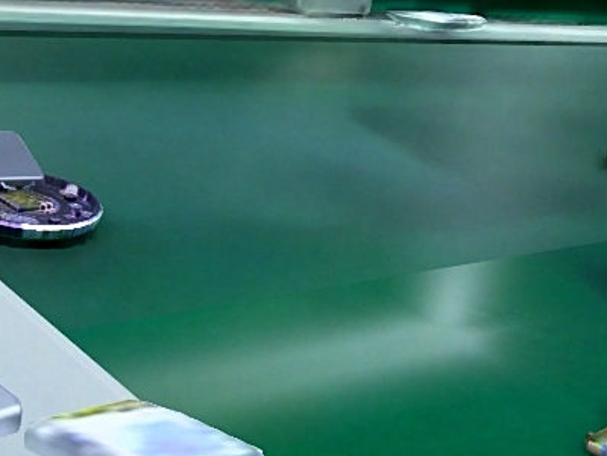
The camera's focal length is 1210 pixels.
What's the distance to the point at column 352, row 316 from the camera position in inches? Just the number. -> 13.2
What's the distance to the point at column 175, row 145 from the camera position in inches? Just the number. -> 17.7
What's the distance to the point at column 500, row 304 from the camera position in inches? Just the number. -> 14.4
What's the distance to the point at column 235, row 430 from the camera position in inches? Just the number. -> 10.4
What's the distance to the point at column 495, row 222 from the camera position in inches? Just the number. -> 17.4
What's the distance to the point at column 378, row 139 from the camera position in inches? Just the number. -> 20.3
Please tell me the depth of the point at column 150, row 216 as seen from the camera. Answer in inches. Just the number. -> 14.8
